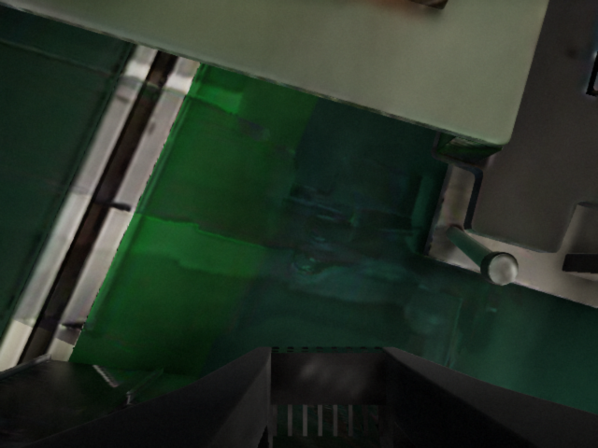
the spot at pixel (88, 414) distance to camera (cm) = 18.6
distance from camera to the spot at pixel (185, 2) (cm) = 12.9
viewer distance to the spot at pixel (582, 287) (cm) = 24.6
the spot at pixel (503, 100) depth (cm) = 12.6
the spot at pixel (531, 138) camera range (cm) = 14.8
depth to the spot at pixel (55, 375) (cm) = 22.9
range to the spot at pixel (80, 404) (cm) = 19.6
